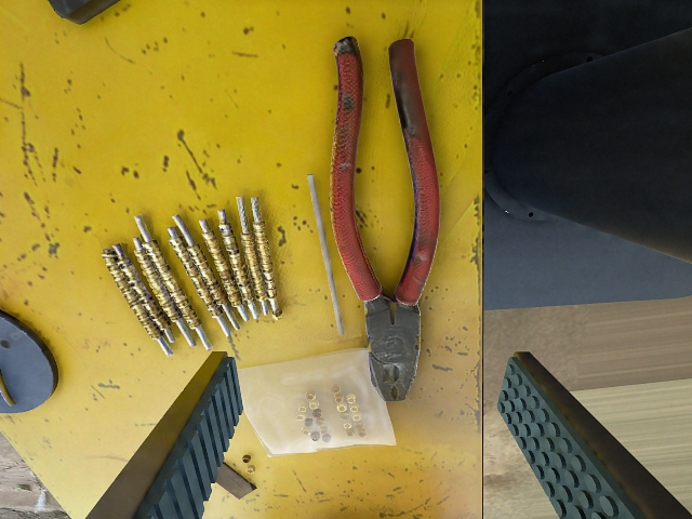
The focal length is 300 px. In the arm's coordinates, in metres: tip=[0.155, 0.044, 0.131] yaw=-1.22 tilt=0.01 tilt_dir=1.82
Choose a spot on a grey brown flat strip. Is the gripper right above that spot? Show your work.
Grey brown flat strip: pixel (236, 484)
Going straight down, the gripper lands at: (361, 289)
Gap right in the picture ≈ -0.096 m
Gap up in the picture ≈ -0.180 m
Picture right, in the arm's axes = (cos(yaw), sin(yaw)) = (cos(-1.22), sin(-1.22)) = (0.344, -0.939)
Picture up, in the arm's axes = (-sin(yaw), cos(yaw)) = (0.939, 0.344)
Move = gap right * picture right + gap up * picture up = -0.096 * (0.344, -0.939) + (-0.180) * (0.939, 0.344) = (-0.202, 0.028) m
New position = tip + move = (0.155, 0.044) + (-0.202, 0.028) = (-0.047, 0.072) m
Distance to move = sqrt((-0.202)^2 + 0.028^2) = 0.204 m
Lined up (within 0.02 m)? 0.204 >= 0.02, so no
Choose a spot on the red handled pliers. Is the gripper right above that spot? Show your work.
Red handled pliers: pixel (383, 332)
Going straight down, the gripper lands at: (361, 289)
Gap right in the picture ≈ 0.013 m
Gap up in the picture ≈ -0.029 m
Picture right, in the arm's axes = (cos(yaw), sin(yaw)) = (cos(-1.22), sin(-1.22)) = (0.344, -0.939)
Picture up, in the arm's axes = (-sin(yaw), cos(yaw)) = (0.939, 0.344)
Move = gap right * picture right + gap up * picture up = 0.013 * (0.344, -0.939) + (-0.029) * (0.939, 0.344) = (-0.023, -0.022) m
New position = tip + move = (0.155, 0.044) + (-0.023, -0.022) = (0.132, 0.022) m
Distance to move = sqrt((-0.023)^2 + (-0.022)^2) = 0.032 m
Lined up (within 0.02 m)? 0.032 >= 0.02, so no
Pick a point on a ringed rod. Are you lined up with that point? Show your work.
Ringed rod: pixel (187, 258)
Going straight down, the gripper lands at: (361, 289)
Gap right in the picture ≈ -0.095 m
Gap up in the picture ≈ 0.014 m
Picture right, in the arm's axes = (cos(yaw), sin(yaw)) = (cos(-1.22), sin(-1.22)) = (0.344, -0.939)
Picture up, in the arm's axes = (-sin(yaw), cos(yaw)) = (0.939, 0.344)
Move = gap right * picture right + gap up * picture up = -0.095 * (0.344, -0.939) + 0.014 * (0.939, 0.344) = (-0.020, 0.094) m
New position = tip + move = (0.155, 0.044) + (-0.020, 0.094) = (0.135, 0.138) m
Distance to move = sqrt((-0.020)^2 + 0.094^2) = 0.096 m
Lined up (within 0.02 m)? 0.096 >= 0.02, so no
